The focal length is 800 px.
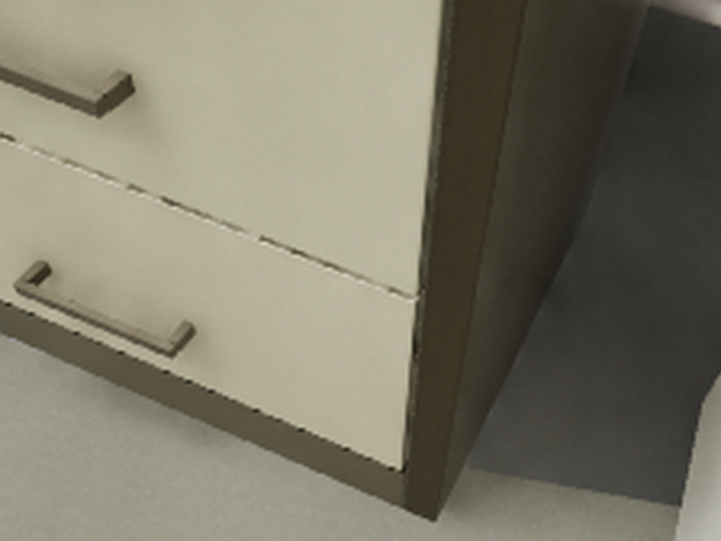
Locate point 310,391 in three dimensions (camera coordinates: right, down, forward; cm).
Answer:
(-2.8, 7.4, 49.4)

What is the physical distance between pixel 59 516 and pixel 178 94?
1.053 ft

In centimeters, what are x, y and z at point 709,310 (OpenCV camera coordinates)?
(31.0, 3.5, 67.0)

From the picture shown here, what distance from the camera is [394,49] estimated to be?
296mm

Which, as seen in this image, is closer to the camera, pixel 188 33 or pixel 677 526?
pixel 188 33

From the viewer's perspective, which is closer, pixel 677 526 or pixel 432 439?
pixel 432 439

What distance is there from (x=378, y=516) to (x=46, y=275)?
0.858ft

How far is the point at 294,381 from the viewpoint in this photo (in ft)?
1.62

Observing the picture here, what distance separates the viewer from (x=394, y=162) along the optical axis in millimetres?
333

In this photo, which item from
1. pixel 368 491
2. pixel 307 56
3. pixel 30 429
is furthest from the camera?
pixel 30 429

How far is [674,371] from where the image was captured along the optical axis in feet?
2.05

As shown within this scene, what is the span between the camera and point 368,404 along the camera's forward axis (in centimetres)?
47.3

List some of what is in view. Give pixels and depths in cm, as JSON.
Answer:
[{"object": "cabinet drawer", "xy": [146, 272], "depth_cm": 48.8}]

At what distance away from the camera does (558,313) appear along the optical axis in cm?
66.7

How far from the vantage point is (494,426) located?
0.59 metres

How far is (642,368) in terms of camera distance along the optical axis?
24.70 inches

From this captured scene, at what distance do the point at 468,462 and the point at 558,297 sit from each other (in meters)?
0.18

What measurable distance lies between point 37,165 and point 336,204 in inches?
7.35
